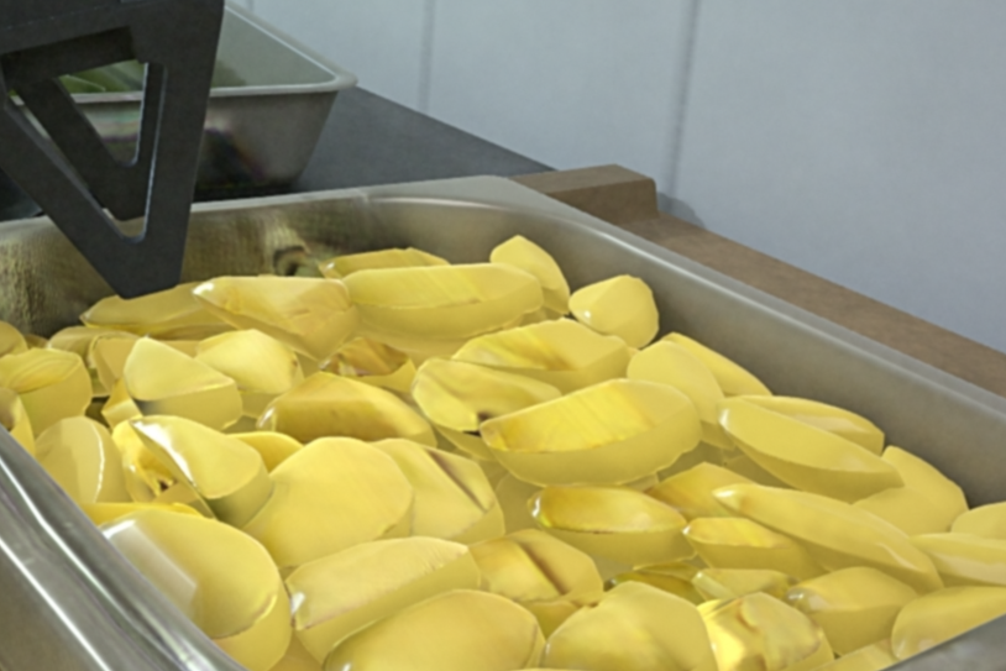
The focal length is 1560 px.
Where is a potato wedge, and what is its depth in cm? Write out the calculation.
Pixel: (177, 389)
Opposite edges: (124, 365), (236, 421)
Apparent span = √((236 − 124)² + (421 − 365)²) = 125 px
Real span ≈ 3.3 cm
Depth = focal length × real span / apparent span = 1560 × 3.3 / 125 = 41.2 cm
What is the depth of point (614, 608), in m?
0.334
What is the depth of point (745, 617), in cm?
34.8
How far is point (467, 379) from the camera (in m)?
0.450
